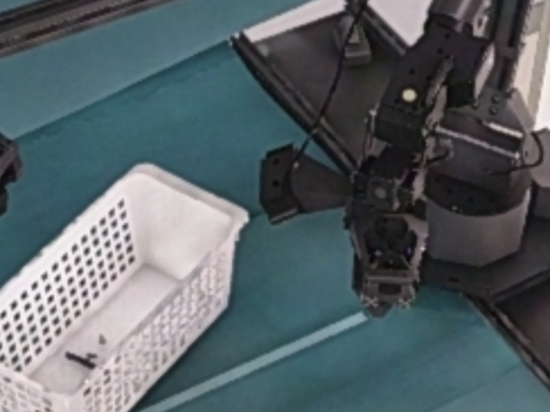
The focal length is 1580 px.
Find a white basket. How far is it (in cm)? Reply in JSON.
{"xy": [199, 228], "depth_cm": 164.1}
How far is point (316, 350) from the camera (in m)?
1.668
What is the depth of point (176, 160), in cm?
183.2
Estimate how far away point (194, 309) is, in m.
1.684
